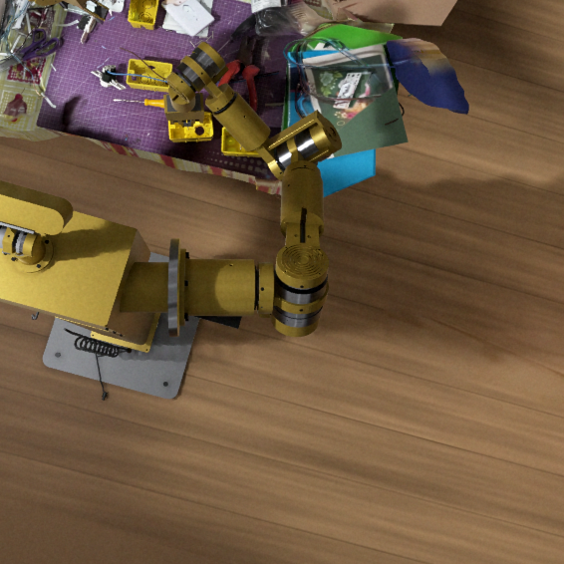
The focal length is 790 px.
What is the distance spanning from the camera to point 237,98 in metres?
1.545

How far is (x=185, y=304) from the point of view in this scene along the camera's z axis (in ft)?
4.565

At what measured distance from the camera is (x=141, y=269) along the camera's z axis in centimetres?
139.3

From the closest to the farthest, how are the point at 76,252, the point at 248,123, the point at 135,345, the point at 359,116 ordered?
the point at 76,252 < the point at 248,123 < the point at 359,116 < the point at 135,345

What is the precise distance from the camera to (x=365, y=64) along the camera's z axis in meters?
1.939

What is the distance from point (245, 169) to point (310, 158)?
40.1cm

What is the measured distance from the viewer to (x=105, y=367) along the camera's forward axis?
8.499ft

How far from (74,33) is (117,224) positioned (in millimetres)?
851

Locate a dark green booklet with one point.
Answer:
(364, 115)

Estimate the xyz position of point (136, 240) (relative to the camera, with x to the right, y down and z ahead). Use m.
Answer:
(-0.248, -0.071, 1.362)

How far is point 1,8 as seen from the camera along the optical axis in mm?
1928

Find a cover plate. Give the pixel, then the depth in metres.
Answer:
(190,12), 1.975 metres

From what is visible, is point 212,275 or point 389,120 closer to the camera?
point 212,275

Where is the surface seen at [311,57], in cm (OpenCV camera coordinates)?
(7.2, -55.5, 194.0)

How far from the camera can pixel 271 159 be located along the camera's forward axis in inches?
63.84

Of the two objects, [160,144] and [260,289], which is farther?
[160,144]

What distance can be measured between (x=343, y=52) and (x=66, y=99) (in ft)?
2.262

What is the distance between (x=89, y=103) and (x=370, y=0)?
0.726m

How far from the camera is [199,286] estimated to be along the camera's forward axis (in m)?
1.384
